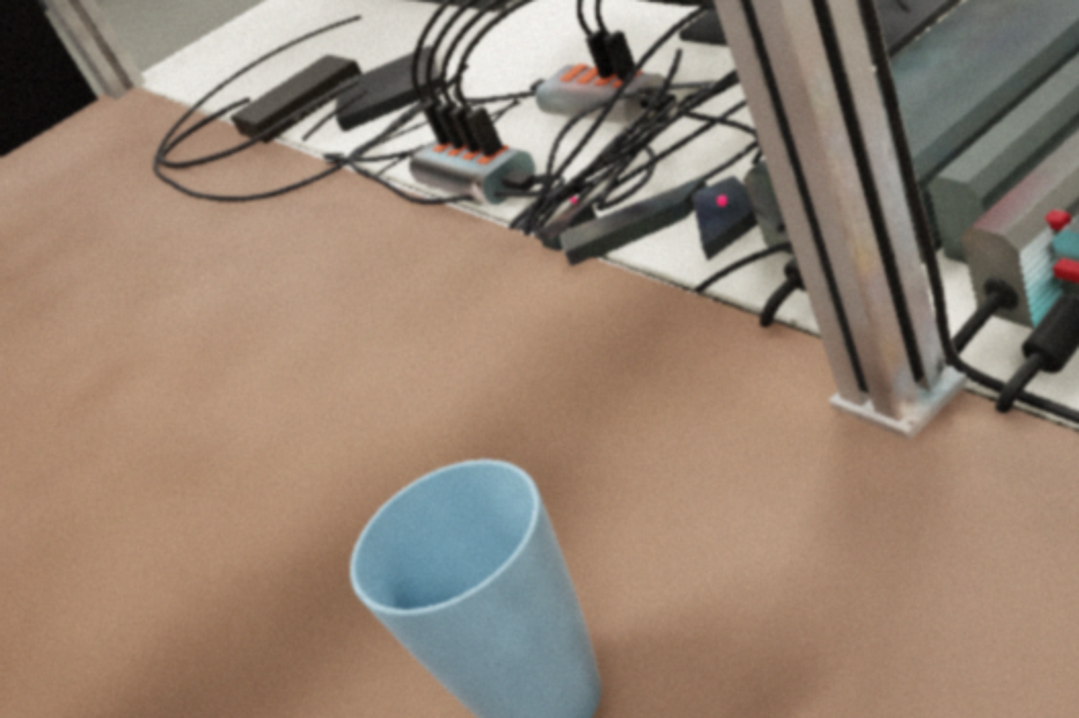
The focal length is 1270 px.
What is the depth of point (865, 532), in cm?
57.7
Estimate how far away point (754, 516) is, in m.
0.608
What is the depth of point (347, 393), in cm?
81.2
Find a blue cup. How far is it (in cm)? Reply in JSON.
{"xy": [461, 561], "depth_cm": 54.9}
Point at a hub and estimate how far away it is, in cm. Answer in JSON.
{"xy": [453, 168], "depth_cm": 96.2}
